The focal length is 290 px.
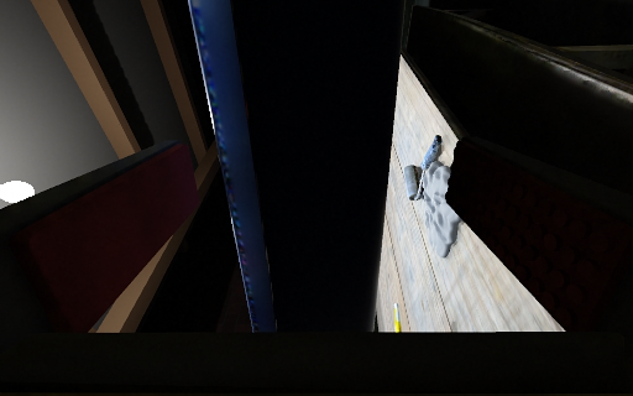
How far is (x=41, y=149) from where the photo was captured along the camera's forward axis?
4.287ft

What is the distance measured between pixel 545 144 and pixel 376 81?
82.5 cm

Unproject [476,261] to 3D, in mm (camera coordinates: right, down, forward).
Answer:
(251, 100, 451)

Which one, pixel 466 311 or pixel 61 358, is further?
pixel 466 311

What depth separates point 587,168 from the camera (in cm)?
58.7

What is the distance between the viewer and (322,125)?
0.082 m

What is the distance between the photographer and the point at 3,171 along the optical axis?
1154mm

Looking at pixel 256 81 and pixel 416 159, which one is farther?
pixel 416 159

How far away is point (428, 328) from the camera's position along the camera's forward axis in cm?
66.3

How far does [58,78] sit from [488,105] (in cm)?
188.4

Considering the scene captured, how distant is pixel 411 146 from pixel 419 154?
0.086m

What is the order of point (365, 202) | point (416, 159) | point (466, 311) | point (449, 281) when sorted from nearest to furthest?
point (365, 202), point (466, 311), point (449, 281), point (416, 159)

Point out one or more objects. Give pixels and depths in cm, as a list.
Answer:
- small grey paint roller (414,189): 69.9 cm

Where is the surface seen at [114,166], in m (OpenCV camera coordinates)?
(-0.048, -0.007, 0.068)

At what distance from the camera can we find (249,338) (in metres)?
0.025

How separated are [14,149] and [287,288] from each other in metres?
1.671

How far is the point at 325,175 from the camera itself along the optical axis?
0.089 m

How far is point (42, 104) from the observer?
1.311 m
